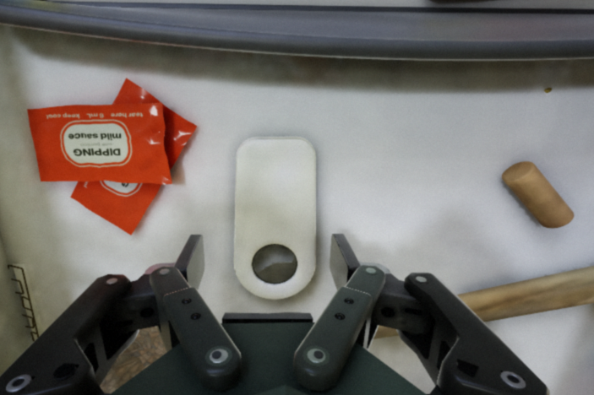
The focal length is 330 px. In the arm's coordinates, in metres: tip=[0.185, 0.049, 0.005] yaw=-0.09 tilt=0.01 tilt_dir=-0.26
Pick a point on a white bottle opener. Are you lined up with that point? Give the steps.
White bottle opener: pixel (286, 200)
Where the gripper would land: (267, 238)
Error right in the picture ≈ 0.011 m
Error up in the picture ≈ 0.023 m
Picture right, in the arm's axes = (cos(yaw), sin(yaw)) = (cos(-0.09), sin(-0.09)) = (0.996, -0.090)
Picture up, in the arm's axes = (-sin(yaw), cos(yaw)) = (0.090, 0.996)
Move = error right × picture right + error up × picture up = 0.011 × (0.996, -0.090) + 0.023 × (0.090, 0.996) = (0.013, 0.022) m
Target = tip + move = (0.185, 0.049) + (0.013, 0.022) = (0.198, 0.071) m
Distance to move = √(0.013² + 0.022²) = 0.026 m
Lined up (within 0.02 m)? 0.026 ≥ 0.02, so no
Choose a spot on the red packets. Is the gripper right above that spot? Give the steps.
Red packets: pixel (108, 153)
Where the gripper would land: (267, 238)
Error right in the picture ≈ -0.084 m
Error up in the picture ≈ 0.051 m
Picture right, in the arm's axes = (cos(yaw), sin(yaw)) = (cos(-0.09), sin(-0.09)) = (0.996, -0.090)
Picture up, in the arm's axes = (-sin(yaw), cos(yaw)) = (0.090, 0.996)
Move = error right × picture right + error up × picture up = -0.084 × (0.996, -0.090) + 0.051 × (0.090, 0.996) = (-0.079, 0.058) m
Target = tip + move = (0.185, 0.049) + (-0.079, 0.058) = (0.106, 0.107) m
Distance to move = √((-0.079)² + 0.058²) = 0.098 m
Lined up (within 0.02 m)? 0.098 ≥ 0.02, so no
